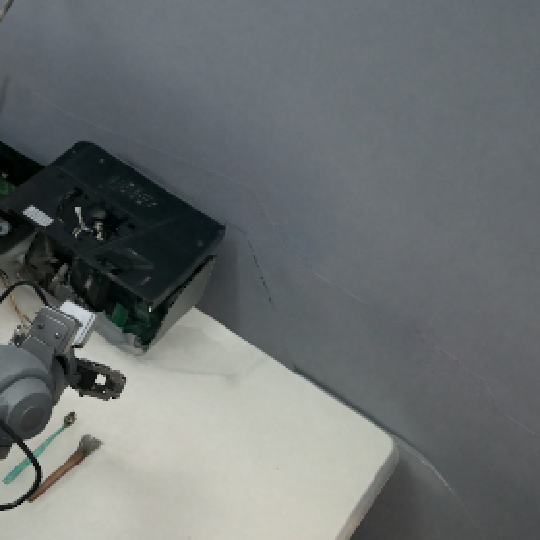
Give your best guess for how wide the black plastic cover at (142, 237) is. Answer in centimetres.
Best guess: 31 centimetres.
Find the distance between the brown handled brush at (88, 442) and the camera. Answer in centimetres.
About 148 centimetres from the camera.
